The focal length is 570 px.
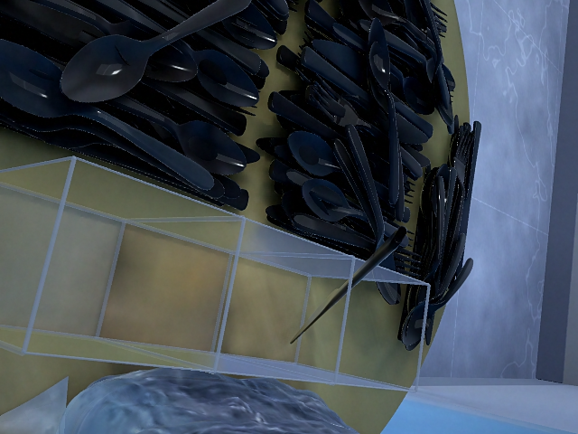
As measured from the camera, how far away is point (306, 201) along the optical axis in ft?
1.247

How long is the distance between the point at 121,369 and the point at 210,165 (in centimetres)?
12.2

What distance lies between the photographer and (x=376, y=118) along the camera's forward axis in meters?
0.441

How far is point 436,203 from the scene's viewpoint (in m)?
0.512

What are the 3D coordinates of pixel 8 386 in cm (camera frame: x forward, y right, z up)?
(26.1, -12.8, -7.7)

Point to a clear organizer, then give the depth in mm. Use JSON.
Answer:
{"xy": [223, 277], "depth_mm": 235}

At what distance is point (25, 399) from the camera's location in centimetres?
26.6

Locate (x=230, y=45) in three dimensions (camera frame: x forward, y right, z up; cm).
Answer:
(33.9, -3.5, 10.1)

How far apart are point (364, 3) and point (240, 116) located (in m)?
0.168

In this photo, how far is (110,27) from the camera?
272 mm

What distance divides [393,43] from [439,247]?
0.569ft

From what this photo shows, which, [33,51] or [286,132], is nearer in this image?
[33,51]

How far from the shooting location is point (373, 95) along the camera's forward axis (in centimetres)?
42.9

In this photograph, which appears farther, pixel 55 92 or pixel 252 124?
pixel 252 124

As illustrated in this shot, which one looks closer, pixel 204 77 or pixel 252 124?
pixel 204 77

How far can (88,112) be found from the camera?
0.872 feet

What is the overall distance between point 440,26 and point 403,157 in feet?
0.520

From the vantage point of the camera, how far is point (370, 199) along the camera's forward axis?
0.411m
